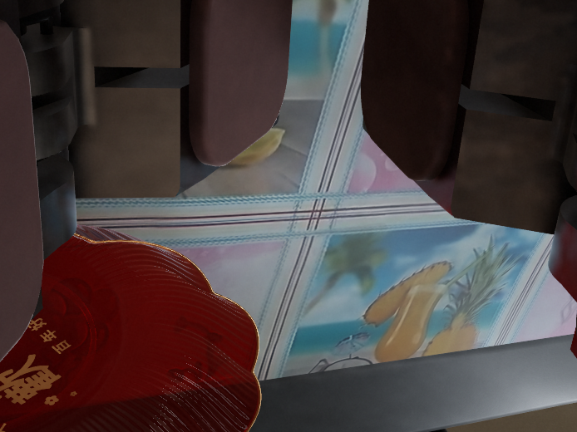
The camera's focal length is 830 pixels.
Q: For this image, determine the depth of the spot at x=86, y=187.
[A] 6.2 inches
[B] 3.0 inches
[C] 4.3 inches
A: C
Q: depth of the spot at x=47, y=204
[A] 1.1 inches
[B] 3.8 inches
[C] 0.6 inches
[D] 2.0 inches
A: B
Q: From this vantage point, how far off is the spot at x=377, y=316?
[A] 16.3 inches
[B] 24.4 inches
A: A
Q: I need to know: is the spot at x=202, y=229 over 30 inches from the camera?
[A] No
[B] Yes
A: A
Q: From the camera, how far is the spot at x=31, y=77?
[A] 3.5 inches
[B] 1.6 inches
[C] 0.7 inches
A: A
